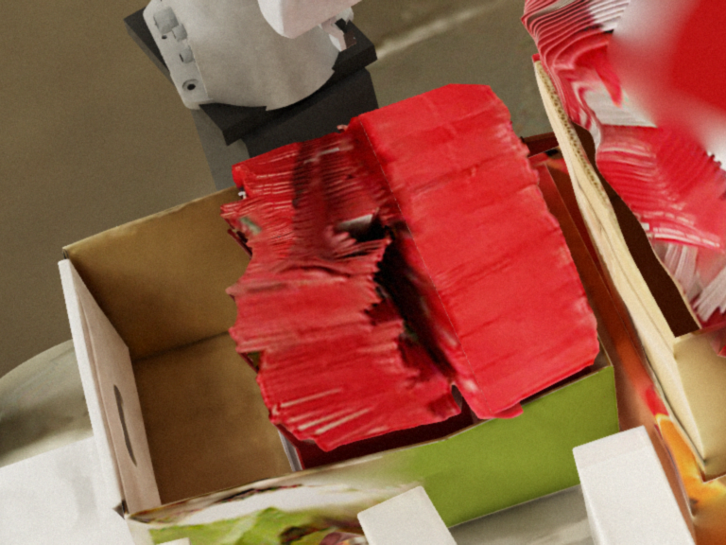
camera to the white box @ (643, 500) distance pls
a. 0.50 metres
b. 2.10 metres
c. 1.03 metres
Answer: b
camera to the point at (646, 256) distance pls
a. 4.35 metres
b. 8.32 metres
c. 2.27 metres
Answer: c
camera to the point at (121, 272) distance pls
a. 2.38 metres
b. 4.66 metres
c. 3.33 metres
d. 1.70 metres
Answer: a
camera to the point at (56, 537) distance pls
a. 15.57 metres
b. 8.27 metres
c. 2.33 metres
d. 4.39 metres
Answer: c
camera to the point at (177, 326) distance pls
a. 2.43 metres
b. 5.01 metres
Answer: a
